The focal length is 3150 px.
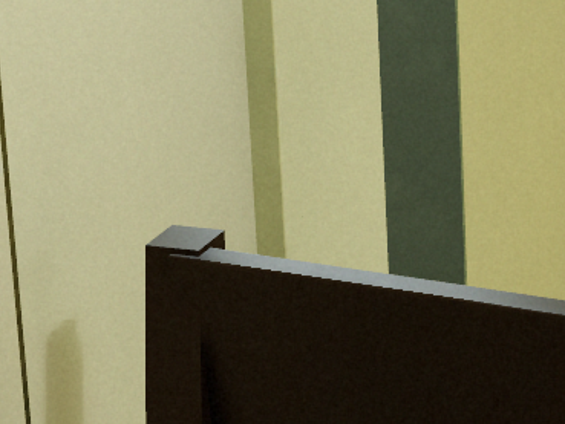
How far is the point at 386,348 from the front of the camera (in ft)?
4.037

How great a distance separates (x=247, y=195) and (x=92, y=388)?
15.5 centimetres

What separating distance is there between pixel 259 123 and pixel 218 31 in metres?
0.057

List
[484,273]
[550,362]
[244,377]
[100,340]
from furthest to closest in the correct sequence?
[484,273] → [100,340] → [244,377] → [550,362]

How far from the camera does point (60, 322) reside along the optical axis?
133.7 cm

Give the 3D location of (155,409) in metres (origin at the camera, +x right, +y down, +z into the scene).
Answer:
(-0.052, 0.081, 1.289)

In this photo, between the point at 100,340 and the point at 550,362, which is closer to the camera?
the point at 550,362

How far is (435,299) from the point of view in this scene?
121.1cm

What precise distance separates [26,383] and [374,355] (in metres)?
0.169

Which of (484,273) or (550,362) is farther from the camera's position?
(484,273)

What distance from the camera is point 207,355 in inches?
50.32

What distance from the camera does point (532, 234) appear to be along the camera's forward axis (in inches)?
71.50

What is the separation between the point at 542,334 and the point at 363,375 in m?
0.085

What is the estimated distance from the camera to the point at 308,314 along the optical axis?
124.5 centimetres

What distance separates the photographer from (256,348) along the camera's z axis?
1.264m

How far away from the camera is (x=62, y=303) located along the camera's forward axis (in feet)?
4.384

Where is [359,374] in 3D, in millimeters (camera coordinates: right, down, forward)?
(30, 64, 1242)
